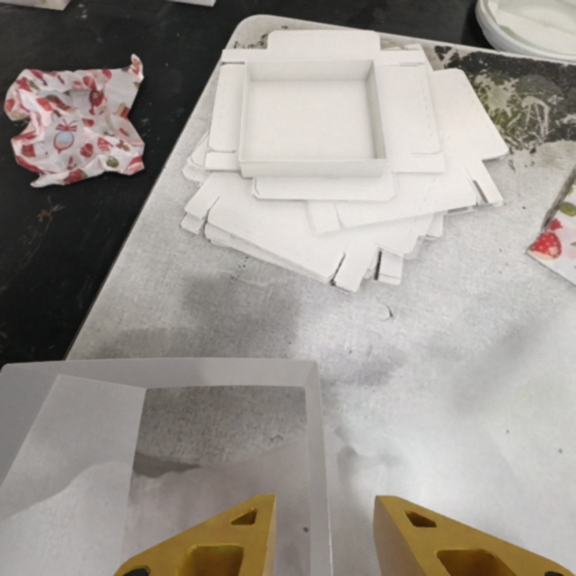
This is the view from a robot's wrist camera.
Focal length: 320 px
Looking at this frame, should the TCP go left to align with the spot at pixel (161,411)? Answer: Yes.
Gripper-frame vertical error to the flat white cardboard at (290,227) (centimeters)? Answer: It's 6.3 centimeters up.
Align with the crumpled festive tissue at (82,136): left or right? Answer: Confirmed: left.
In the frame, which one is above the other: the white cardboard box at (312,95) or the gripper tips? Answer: The white cardboard box at (312,95) appears above the gripper tips in the frame.
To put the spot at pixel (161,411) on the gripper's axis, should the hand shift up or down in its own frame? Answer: In the tool frame, the vertical direction toward the spot at pixel (161,411) is down.
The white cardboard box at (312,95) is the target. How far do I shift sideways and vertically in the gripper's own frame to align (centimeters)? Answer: It's 1.1 centimeters to the right and 16.5 centimeters up.
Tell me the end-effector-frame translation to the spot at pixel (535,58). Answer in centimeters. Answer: The fingertips will meet the spot at pixel (535,58) after a gripper-frame move of 21.7 centimeters to the right, 20.8 centimeters up and 26.8 centimeters forward.
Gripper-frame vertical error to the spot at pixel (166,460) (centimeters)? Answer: For the arm to point straight at the spot at pixel (166,460), its up/down shift in the tool frame is 5.8 centimeters down.
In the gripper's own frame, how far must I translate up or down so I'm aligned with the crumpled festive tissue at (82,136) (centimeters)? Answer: The gripper's vertical error to the crumpled festive tissue at (82,136), expressed in its own frame, is 13.7 centimeters up.
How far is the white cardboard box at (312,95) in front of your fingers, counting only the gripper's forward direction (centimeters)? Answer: 22.5 centimeters in the pointing direction.
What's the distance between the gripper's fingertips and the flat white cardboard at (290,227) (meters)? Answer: Estimated at 0.172 meters.
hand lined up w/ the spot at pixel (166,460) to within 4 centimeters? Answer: No.
